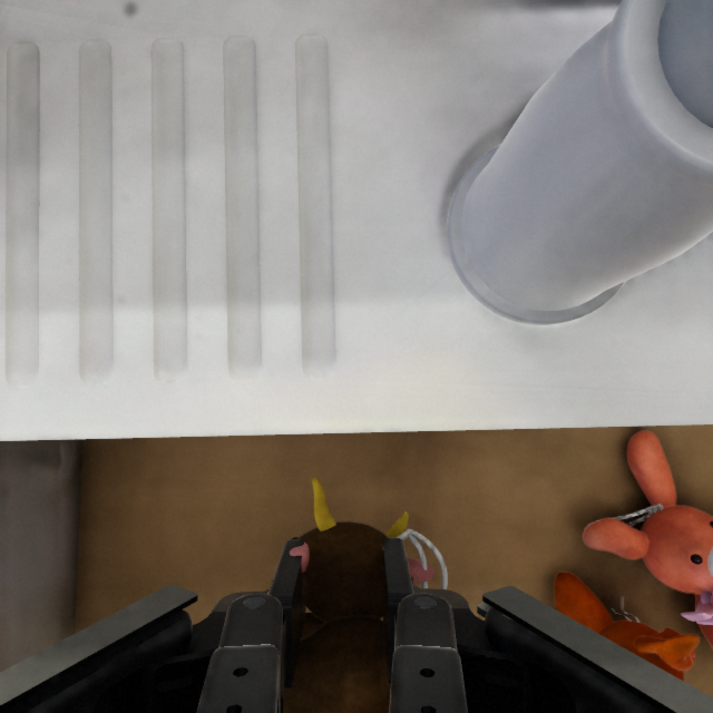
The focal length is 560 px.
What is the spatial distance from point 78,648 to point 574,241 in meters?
0.112

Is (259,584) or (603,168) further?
(259,584)

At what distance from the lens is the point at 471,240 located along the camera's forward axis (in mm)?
128

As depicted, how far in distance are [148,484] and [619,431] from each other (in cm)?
20.1

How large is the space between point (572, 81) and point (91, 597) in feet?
0.818

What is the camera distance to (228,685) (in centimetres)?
8.8

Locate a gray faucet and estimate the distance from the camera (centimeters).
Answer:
(563,196), 8.5 centimeters

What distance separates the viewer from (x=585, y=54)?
77 mm

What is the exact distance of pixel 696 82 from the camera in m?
0.060

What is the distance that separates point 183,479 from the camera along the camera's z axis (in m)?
0.238

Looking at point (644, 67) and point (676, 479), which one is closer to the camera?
point (644, 67)

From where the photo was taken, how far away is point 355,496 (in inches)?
9.32

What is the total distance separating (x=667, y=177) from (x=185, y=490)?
0.711ft

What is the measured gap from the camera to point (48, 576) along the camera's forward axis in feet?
0.699

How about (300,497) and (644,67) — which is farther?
(300,497)

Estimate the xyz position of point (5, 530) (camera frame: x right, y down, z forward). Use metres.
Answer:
(-0.118, 0.059, 0.188)

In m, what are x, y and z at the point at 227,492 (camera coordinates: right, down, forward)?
(-0.055, 0.058, 0.237)

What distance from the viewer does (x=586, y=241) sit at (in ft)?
0.292

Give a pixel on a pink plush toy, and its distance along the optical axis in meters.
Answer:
[684,568], 0.199 meters
